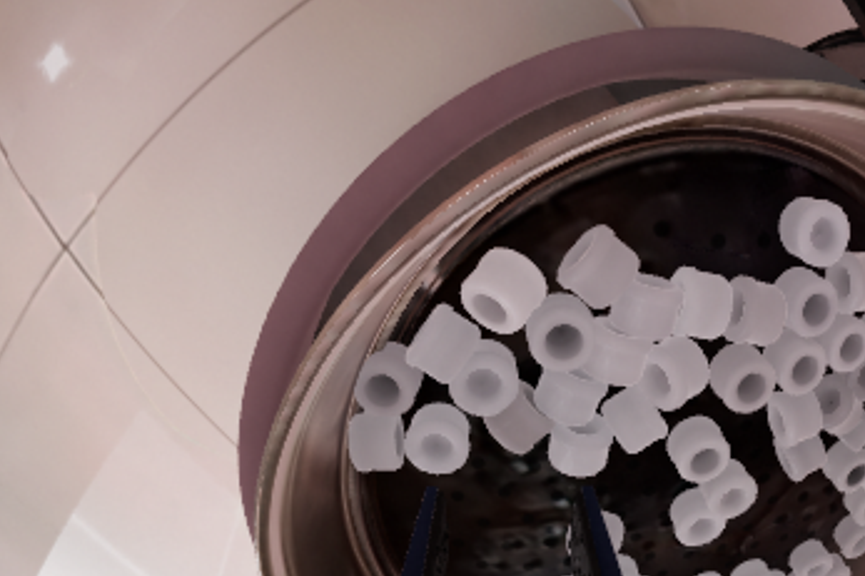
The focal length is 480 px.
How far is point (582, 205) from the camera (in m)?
0.153
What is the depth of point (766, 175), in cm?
14.6
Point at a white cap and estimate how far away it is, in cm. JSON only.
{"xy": [756, 310], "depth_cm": 14.5}
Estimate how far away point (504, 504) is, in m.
0.205
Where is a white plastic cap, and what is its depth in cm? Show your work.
Location: (432, 442)
Opposite edges: (436, 403), (436, 473)
Apparent size = 473 - 403 = 70 px
Physical size ≈ 2.6 cm
Distance from the camera = focal length · physical size / apparent size = 480 · 2.6 / 70 = 17.8 cm
